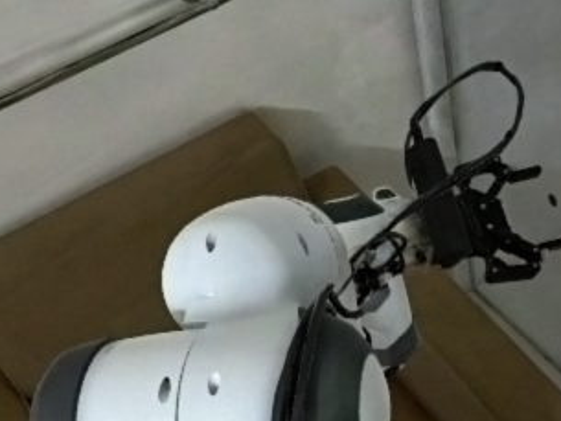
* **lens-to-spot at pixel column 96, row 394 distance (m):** 0.6
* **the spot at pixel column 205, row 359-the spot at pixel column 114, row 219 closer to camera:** spot at pixel column 205, row 359
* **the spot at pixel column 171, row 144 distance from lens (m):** 1.7
